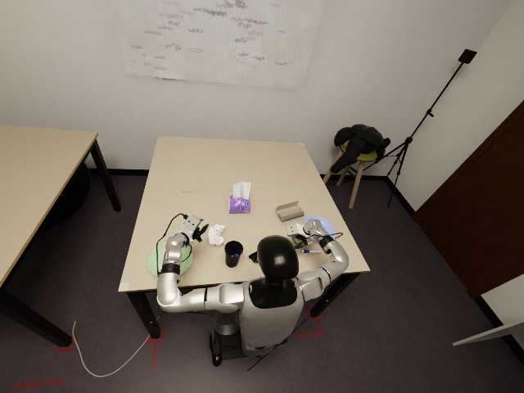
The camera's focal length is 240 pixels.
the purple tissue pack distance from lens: 1.34 metres.
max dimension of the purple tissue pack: 0.18 metres.
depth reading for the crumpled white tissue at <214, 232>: 1.17 metres.
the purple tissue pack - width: 0.11 metres.
